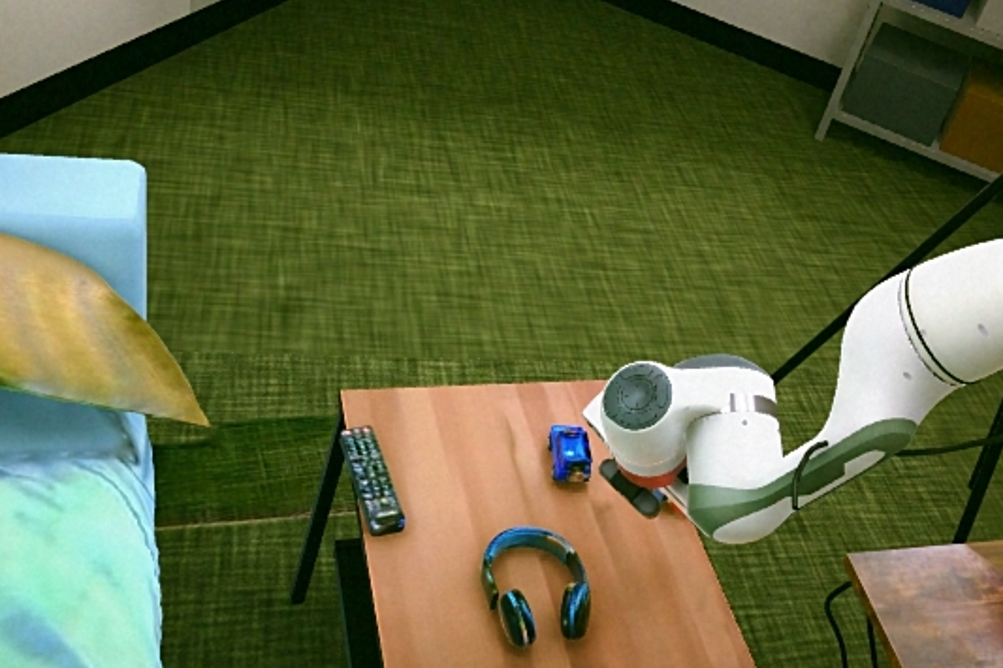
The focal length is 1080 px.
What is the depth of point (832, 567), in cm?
212.3
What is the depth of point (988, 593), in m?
1.366
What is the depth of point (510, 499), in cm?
144.5
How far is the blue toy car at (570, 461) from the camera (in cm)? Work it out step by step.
Real size ~ 8.1 cm
Edge pixels: (570, 425), (570, 483)
Apparent size = 483 - 425 = 58 px
Distance = focal length * real size / apparent size = 1080 * 8.1 / 58 = 150.8 cm
